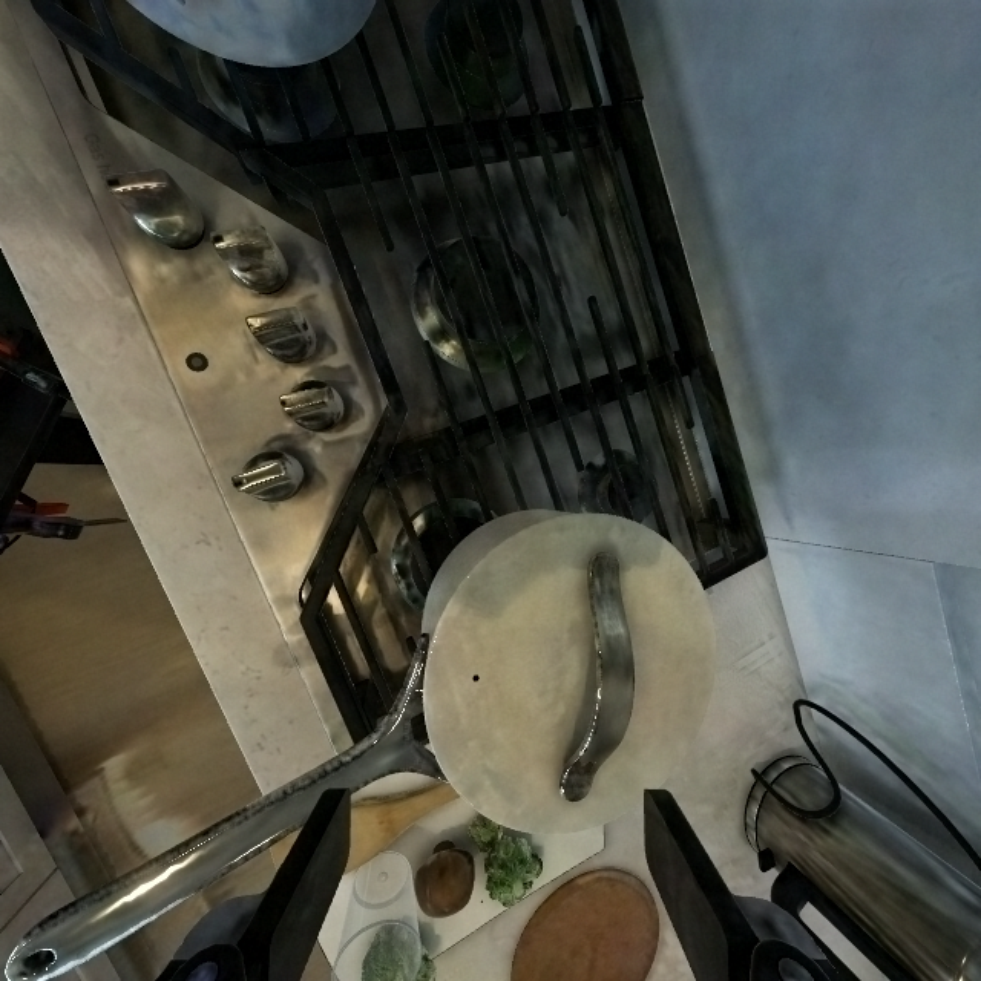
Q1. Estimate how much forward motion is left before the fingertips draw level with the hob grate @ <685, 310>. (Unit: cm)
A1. 24.7 cm from the fingertips.

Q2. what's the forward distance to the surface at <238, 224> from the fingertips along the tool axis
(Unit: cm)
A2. The surface at <238, 224>: 17.8 cm.

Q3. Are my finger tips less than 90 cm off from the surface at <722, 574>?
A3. Yes.

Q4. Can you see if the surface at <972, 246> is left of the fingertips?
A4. No.

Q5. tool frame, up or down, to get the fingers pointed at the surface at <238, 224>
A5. The gripper should go up.

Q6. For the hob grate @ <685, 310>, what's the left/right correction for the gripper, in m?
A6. Probably 0.207 m right.

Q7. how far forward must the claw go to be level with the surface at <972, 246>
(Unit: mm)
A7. I'd say 114 mm.

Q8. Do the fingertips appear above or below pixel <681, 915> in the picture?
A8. In the picture, the fingertips are above pixel <681, 915>.

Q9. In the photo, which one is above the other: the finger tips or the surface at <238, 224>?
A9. In the photo, the surface at <238, 224> is above the finger tips.

